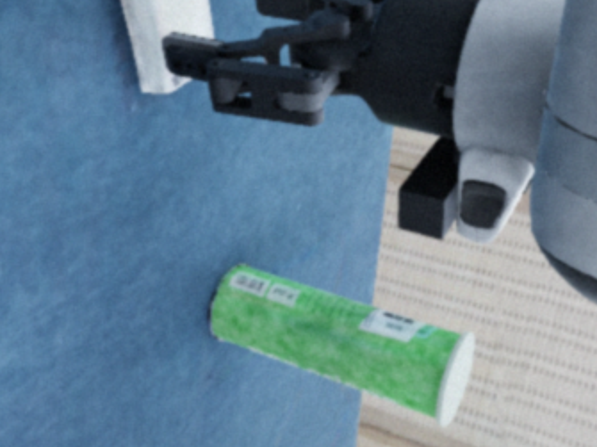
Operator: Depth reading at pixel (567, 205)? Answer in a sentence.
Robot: Pixel (567, 205) sits 9.2 in from the camera.
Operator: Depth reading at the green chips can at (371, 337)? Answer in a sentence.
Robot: The green chips can at (371, 337) sits 21.0 in from the camera.
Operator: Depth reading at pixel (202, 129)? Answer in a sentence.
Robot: Pixel (202, 129) sits 20.7 in from the camera.
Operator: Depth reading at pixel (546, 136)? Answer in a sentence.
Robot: Pixel (546, 136) sits 9.8 in from the camera.
